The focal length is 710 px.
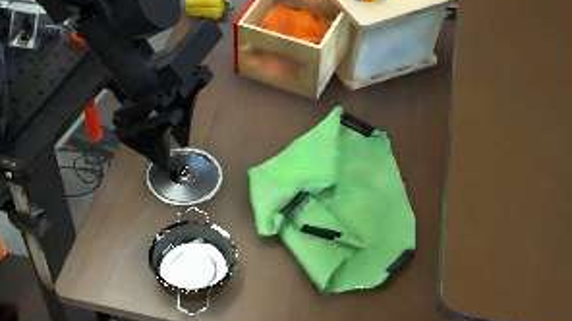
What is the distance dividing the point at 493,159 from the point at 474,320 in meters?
0.20

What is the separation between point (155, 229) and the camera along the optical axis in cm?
83.5

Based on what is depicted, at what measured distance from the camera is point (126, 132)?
0.81 meters

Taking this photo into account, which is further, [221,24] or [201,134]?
[221,24]

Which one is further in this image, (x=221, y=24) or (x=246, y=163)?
(x=221, y=24)

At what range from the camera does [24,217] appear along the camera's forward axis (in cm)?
85.8

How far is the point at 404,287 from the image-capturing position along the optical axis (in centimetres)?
81.1

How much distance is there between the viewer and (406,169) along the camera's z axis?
937 millimetres

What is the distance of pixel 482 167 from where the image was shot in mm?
767

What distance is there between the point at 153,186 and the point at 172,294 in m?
0.17

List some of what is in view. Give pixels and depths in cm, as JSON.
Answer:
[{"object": "wooden chest", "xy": [387, 33], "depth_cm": 99.5}, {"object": "yellow pepper", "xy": [201, 2], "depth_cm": 109.8}, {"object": "silver pot lid", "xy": [205, 171], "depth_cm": 90.1}, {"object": "green cloth", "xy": [364, 223], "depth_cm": 85.8}]

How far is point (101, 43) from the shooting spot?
2.495 ft

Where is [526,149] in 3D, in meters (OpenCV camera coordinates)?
(0.255, -0.009, 0.791)

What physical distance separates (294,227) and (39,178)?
0.44 m

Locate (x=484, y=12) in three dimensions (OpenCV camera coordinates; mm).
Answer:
(250, -186, 955)

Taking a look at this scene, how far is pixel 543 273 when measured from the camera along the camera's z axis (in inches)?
26.77

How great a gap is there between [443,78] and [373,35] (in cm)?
14.6
